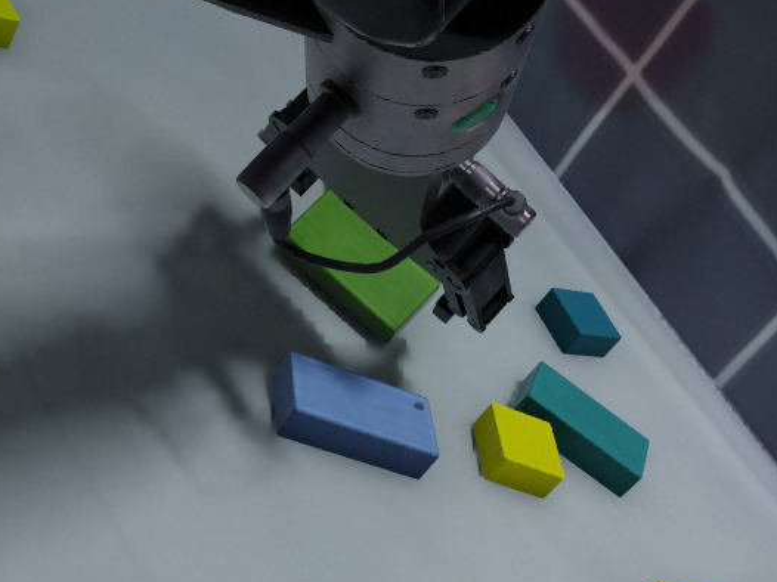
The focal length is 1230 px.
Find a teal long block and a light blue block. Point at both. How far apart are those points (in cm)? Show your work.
Teal long block: pixel (616, 443), depth: about 51.9 cm
Light blue block: pixel (339, 411), depth: about 43.2 cm
Offset in the image plane: about 11.5 cm
Depth offset = 51.9 - 43.2 = 8.7 cm
Distance = sqrt(offset in the image plane^2 + depth offset^2) = sqrt(11.5^2 + 8.7^2) = 14.4 cm
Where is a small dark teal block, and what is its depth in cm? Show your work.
Location: (590, 336)
Edges: (555, 288), (599, 357)
Apparent size = sqrt((599 - 555)^2 + (357 - 288)^2) = 82 px
Real size: about 4.0 cm
Distance from the camera = focal length * real size / apparent size = 1230 * 4.0 / 82 = 60.0 cm
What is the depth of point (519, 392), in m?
0.527
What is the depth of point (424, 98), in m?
0.282
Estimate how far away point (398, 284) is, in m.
0.493
